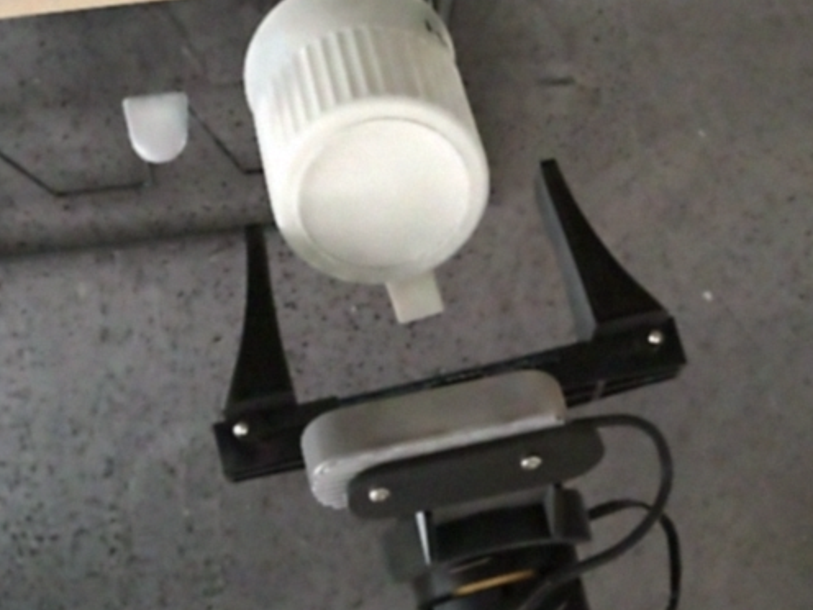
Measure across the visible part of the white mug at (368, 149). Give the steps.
Physical size ≈ 7.4 cm
Endpoints: (267, 175), (475, 123)
Size in the image = √((475 - 267)² + (175 - 123)²) = 214 px
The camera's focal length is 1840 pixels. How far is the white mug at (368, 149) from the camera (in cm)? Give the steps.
Depth = focal length × physical size / size in the image = 1840 × 7.4 / 214 = 63.6 cm
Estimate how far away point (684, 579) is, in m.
0.775
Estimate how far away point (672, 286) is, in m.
0.792
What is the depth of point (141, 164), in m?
0.793
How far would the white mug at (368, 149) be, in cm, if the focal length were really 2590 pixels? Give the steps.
Depth = focal length × physical size / size in the image = 2590 × 7.4 / 214 = 89.6 cm
